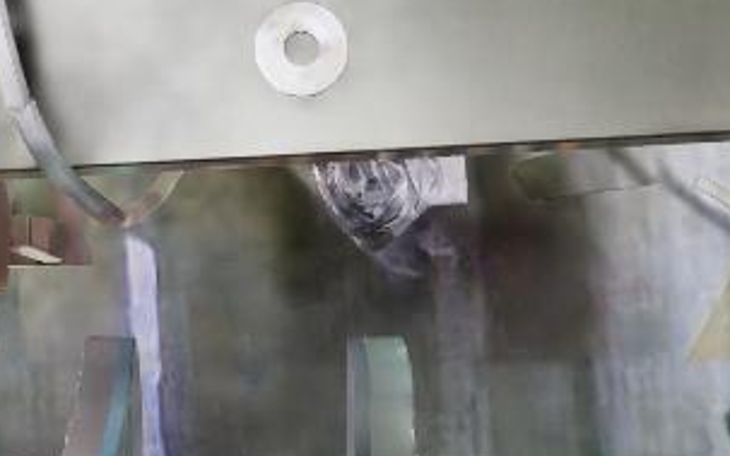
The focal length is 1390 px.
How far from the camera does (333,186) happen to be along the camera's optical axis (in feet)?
3.505

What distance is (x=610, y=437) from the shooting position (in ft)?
3.669

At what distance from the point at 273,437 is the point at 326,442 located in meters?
0.042

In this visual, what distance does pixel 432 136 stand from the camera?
0.273 meters

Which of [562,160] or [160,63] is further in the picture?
[562,160]

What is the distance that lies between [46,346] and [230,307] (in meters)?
0.151

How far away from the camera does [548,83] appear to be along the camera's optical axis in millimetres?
274

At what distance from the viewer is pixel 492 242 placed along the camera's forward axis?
3.674 ft

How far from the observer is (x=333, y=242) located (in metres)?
1.117

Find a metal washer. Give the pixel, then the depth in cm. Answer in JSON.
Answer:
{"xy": [319, 27], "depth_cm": 27.1}

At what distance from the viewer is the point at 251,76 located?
27.3cm

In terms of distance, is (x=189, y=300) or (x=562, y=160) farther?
(x=189, y=300)

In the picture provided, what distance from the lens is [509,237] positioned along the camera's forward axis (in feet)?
3.675

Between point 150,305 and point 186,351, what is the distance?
47 mm

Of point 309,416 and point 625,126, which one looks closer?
point 625,126

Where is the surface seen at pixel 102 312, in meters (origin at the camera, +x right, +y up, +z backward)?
(-0.212, -0.068, -1.111)

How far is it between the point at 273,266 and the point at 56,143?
2.773ft

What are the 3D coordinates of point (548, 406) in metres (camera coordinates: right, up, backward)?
(0.145, -0.141, -1.118)
